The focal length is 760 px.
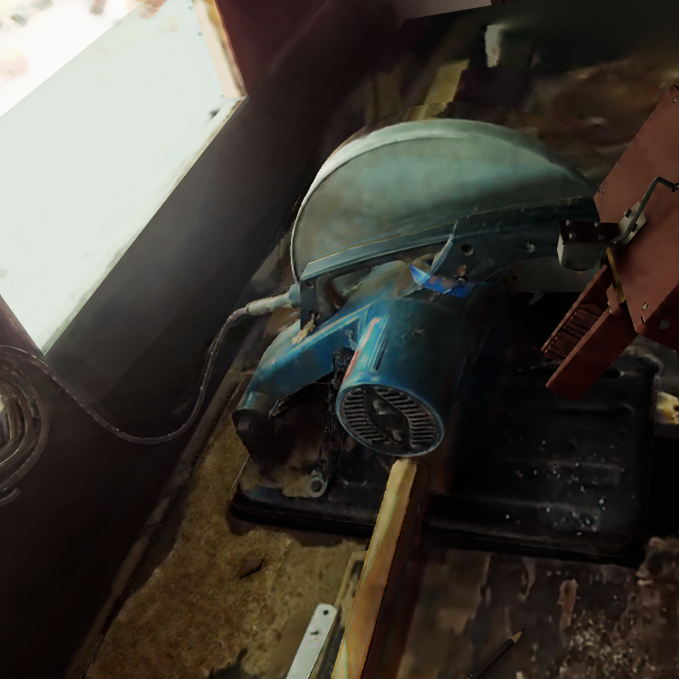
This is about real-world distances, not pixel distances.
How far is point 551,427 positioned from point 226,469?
38.6 centimetres

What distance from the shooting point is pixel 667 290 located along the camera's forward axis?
0.360 meters

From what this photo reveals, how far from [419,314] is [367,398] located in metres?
0.094

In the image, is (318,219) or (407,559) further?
(318,219)

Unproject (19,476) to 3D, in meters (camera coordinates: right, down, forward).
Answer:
(-0.285, 0.122, 0.674)

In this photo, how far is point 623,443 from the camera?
2.575 ft

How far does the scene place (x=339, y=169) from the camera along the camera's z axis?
74.8 centimetres

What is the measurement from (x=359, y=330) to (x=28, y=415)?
325 mm

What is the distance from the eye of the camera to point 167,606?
0.795 meters

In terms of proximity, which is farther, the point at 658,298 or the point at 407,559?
the point at 407,559

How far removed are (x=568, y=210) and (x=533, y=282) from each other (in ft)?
0.585

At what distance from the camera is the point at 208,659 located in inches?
28.97

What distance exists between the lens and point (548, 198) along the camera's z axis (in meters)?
0.701

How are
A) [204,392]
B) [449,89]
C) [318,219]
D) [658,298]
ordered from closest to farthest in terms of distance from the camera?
[658,298] → [318,219] → [204,392] → [449,89]

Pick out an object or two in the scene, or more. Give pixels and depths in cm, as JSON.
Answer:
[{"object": "flat strip", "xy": [309, 647], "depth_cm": 71.9}, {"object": "long wooden strip", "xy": [402, 496], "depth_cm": 76.0}]

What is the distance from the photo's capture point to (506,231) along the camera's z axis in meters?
0.615

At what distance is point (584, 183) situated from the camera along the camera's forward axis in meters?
0.680

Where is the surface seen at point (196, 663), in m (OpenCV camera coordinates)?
(-0.139, 0.316, 0.736)
